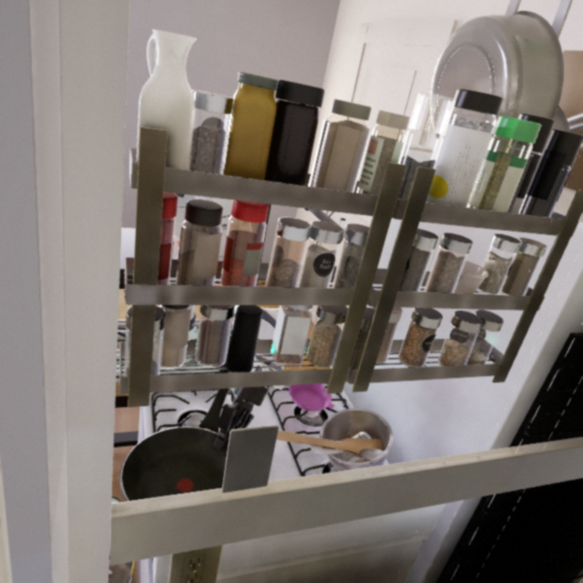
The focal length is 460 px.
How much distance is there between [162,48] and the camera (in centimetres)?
42.7

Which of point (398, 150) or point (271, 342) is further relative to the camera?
point (271, 342)

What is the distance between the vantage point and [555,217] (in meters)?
0.711

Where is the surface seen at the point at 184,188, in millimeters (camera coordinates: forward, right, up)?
(471, -110, 106)

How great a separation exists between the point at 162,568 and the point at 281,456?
1.338 feet

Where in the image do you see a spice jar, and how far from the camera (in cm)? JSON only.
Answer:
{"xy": [411, 345], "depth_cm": 71.6}

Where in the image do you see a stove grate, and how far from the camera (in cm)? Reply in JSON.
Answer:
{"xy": [159, 395], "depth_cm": 123.1}

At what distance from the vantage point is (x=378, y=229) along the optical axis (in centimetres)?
56.2

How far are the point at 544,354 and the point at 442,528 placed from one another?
0.530 m

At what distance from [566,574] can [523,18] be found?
156.8 cm

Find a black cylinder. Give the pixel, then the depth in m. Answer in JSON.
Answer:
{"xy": [240, 330], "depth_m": 0.596}

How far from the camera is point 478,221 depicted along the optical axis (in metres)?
0.611

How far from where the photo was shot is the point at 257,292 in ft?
1.814

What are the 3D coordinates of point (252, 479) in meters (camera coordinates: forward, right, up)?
(0.689, -0.058, -0.282)

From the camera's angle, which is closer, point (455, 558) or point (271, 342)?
point (271, 342)

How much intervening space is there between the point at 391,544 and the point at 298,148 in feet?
2.972

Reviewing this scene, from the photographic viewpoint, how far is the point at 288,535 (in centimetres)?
88.0

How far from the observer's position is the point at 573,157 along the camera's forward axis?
2.112 feet

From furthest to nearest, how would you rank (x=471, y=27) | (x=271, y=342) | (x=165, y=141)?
1. (x=471, y=27)
2. (x=271, y=342)
3. (x=165, y=141)

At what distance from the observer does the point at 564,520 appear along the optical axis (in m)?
1.240
